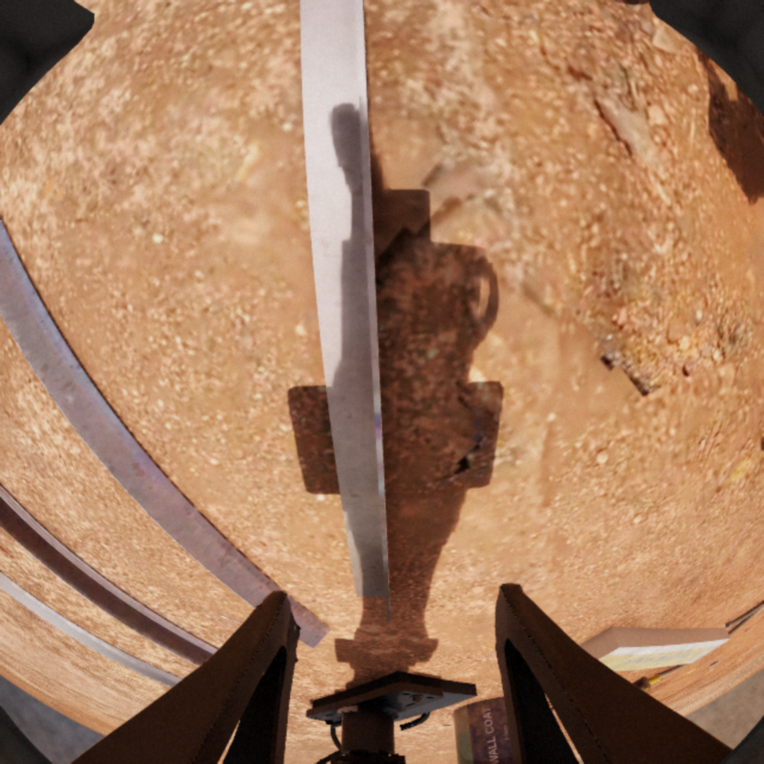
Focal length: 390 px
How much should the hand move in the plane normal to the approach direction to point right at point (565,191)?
7.2 centimeters right; 11.1 centimeters up
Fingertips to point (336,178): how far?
approx. 14.1 centimeters
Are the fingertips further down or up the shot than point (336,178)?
down
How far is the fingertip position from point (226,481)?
approx. 14.4 centimeters
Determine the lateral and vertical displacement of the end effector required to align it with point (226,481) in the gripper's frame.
9.0 centimeters left; 3.8 centimeters down
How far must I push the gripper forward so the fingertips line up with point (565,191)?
approx. 9.1 centimeters
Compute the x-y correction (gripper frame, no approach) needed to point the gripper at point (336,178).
2.0 centimeters left; 11.0 centimeters up
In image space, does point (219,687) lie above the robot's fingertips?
no
